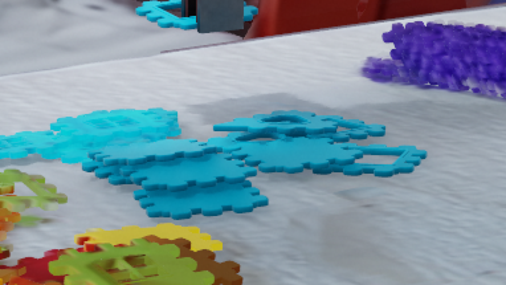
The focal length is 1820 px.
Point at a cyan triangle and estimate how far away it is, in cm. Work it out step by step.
Position in the image: (309, 127)
Opposite edges: (233, 121), (332, 121)
Size in pixels = 332 - 233 = 99 px
Real size ~ 5.2 cm
Distance from the camera = focal length * real size / size in pixels = 1820 * 5.2 / 99 = 95.6 cm
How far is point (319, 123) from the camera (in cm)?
95.0
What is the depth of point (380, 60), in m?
1.142
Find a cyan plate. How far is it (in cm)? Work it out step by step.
Position in the image: (141, 151)
Opposite edges: (92, 159), (213, 144)
Size in pixels = sqrt((213 - 92)**2 + (159 - 144)**2) = 122 px
Real size ~ 5.8 cm
Distance from the camera = focal length * real size / size in pixels = 1820 * 5.8 / 122 = 86.5 cm
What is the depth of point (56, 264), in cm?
69.5
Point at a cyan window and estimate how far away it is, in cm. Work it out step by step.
Position in the image: (80, 131)
Opposite edges: (61, 132), (161, 118)
Size in pixels = sqrt((161 - 61)**2 + (132 - 118)**2) = 101 px
Real size ~ 5.6 cm
Distance from the camera = focal length * real size / size in pixels = 1820 * 5.6 / 101 = 100.9 cm
